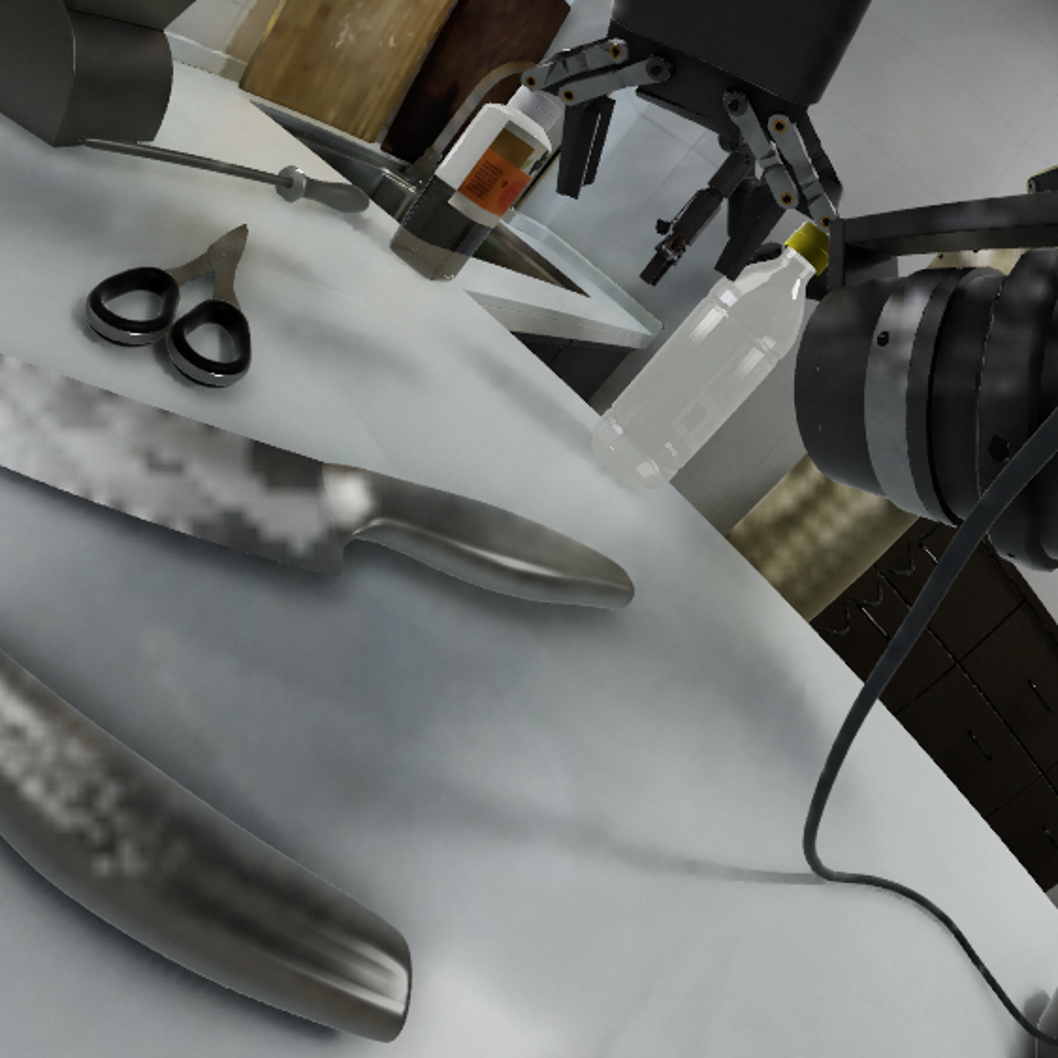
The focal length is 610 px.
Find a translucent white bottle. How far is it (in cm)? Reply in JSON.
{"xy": [721, 347], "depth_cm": 34.8}
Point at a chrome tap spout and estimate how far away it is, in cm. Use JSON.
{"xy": [514, 66], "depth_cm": 90.1}
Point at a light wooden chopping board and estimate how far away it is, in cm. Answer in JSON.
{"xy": [320, 55], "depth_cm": 74.5}
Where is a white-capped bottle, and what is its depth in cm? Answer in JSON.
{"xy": [518, 147], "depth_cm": 42.3}
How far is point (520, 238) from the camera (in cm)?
117.5
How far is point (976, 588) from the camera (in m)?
0.924
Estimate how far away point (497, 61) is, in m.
1.029
